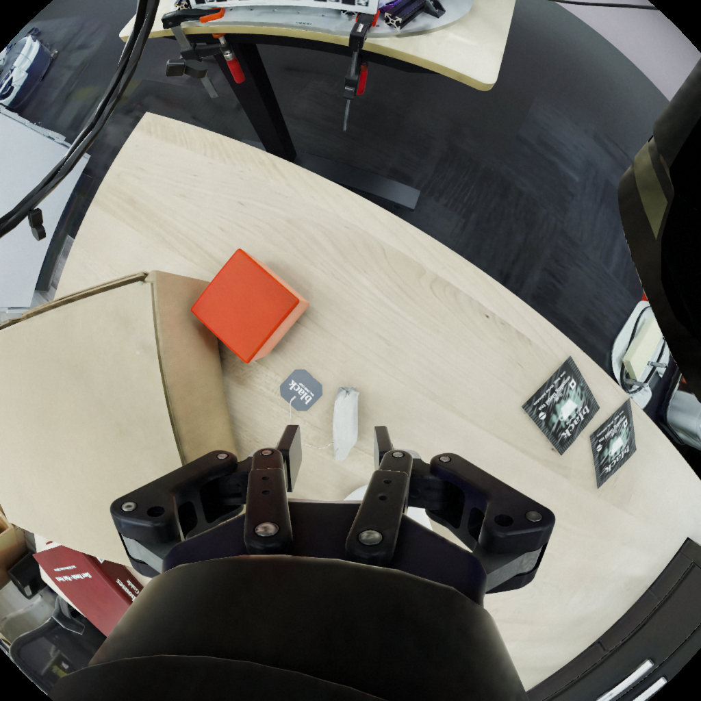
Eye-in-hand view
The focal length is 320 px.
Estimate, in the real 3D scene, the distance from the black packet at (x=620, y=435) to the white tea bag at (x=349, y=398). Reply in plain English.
Measured in 3D, the distance from the black packet at (x=620, y=435) to the white tea bag at (x=349, y=398) is 293 mm.

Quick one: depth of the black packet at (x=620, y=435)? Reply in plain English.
The black packet at (x=620, y=435) has a depth from the camera of 240 mm.

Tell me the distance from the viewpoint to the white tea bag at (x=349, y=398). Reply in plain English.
The camera is separated from the white tea bag at (x=349, y=398) by 209 mm.

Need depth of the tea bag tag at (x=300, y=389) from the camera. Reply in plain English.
The camera sees the tea bag tag at (x=300, y=389) at a depth of 237 mm.

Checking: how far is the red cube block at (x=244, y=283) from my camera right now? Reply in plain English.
The red cube block at (x=244, y=283) lies at roughly 178 mm from the camera.

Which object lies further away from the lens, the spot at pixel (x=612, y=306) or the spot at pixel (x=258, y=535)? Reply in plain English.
In this photo, of the spot at pixel (x=612, y=306) and the spot at pixel (x=258, y=535), the more distant one is the spot at pixel (x=612, y=306).

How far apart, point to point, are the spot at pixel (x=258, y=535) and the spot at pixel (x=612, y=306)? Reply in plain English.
Measured point to point, the spot at pixel (x=258, y=535) and the spot at pixel (x=612, y=306) are 1612 mm apart.

